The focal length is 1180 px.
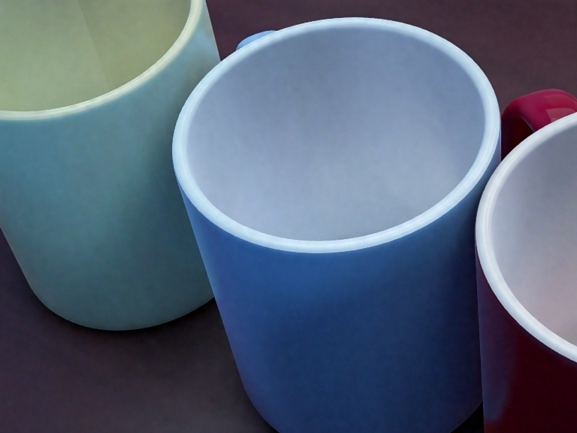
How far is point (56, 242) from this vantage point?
345mm

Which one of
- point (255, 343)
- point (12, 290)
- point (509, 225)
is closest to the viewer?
point (509, 225)

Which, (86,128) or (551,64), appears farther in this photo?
(551,64)

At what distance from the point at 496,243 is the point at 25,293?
0.182 metres

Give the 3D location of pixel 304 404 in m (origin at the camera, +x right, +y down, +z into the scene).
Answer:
(0.004, 0.051, 0.318)

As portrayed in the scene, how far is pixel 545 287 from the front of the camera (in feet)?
1.051

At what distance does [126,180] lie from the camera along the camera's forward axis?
327 millimetres

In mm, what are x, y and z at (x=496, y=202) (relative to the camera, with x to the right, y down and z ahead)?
(47, -3, 268)

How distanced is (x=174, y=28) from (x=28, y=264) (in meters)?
0.087

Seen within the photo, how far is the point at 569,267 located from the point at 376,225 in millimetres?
72

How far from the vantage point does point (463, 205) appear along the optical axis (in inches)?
10.61

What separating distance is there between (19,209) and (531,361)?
0.524 feet

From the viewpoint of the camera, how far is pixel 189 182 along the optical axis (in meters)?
0.282

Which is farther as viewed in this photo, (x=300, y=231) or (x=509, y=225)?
(x=300, y=231)

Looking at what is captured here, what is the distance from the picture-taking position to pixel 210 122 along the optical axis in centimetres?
31.0

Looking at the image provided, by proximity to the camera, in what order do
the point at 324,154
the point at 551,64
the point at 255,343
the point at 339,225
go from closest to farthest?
1. the point at 255,343
2. the point at 324,154
3. the point at 339,225
4. the point at 551,64

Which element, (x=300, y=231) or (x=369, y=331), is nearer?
(x=369, y=331)

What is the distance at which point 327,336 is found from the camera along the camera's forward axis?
288 millimetres

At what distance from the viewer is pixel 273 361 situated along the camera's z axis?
308mm

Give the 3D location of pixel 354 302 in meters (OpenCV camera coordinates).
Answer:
(0.015, 0.020, 0.277)

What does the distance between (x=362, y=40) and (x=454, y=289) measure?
0.241ft

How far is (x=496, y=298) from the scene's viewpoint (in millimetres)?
251

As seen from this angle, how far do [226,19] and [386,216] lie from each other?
0.144 meters
